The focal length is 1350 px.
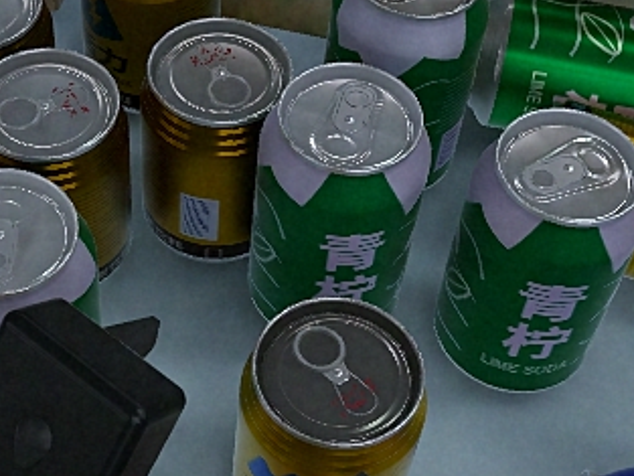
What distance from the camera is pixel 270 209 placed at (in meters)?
0.513

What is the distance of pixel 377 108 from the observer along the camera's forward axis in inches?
19.92

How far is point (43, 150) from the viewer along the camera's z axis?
51.1 cm

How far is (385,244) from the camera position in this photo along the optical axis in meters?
0.515

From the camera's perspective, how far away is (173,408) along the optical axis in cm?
29.4

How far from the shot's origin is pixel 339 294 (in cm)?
53.4

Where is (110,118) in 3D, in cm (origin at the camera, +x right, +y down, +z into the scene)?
(-8.2, -4.7, 52.6)

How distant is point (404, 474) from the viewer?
481mm

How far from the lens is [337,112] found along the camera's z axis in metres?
0.501

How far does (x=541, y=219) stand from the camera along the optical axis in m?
0.481

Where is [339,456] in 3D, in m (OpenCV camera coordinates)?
(0.007, 0.072, 0.448)
